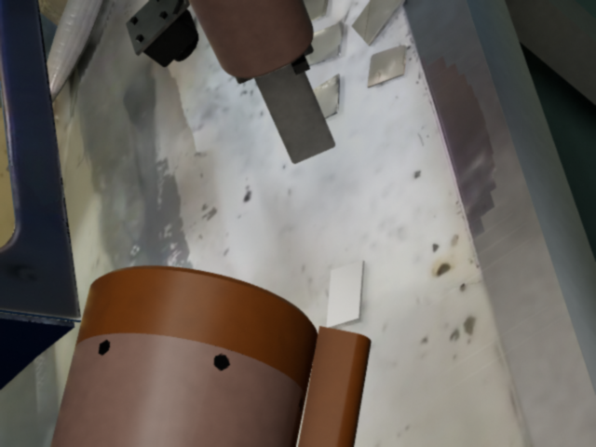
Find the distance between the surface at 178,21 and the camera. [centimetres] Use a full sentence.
The depth at the surface at 178,21 is 91.2cm.

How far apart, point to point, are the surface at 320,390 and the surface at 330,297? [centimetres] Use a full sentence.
The distance from the surface at 320,390 to the surface at 330,297 is 56.1cm.

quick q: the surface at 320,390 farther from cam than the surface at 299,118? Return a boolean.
False

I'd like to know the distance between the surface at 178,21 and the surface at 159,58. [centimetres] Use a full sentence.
distance from the surface at 178,21 to the surface at 159,58 is roughly 2.1cm

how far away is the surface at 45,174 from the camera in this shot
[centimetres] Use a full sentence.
The surface at 45,174 lies at roughly 93.2cm from the camera.

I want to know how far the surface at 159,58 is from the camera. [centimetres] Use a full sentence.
The camera sees the surface at 159,58 at a depth of 92.1cm.

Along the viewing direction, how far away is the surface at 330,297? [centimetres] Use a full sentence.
The surface at 330,297 lies at roughly 100.2cm from the camera.

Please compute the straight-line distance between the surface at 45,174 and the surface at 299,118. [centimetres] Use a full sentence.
Going straight from the surface at 45,174 to the surface at 299,118 covers 12.4cm.

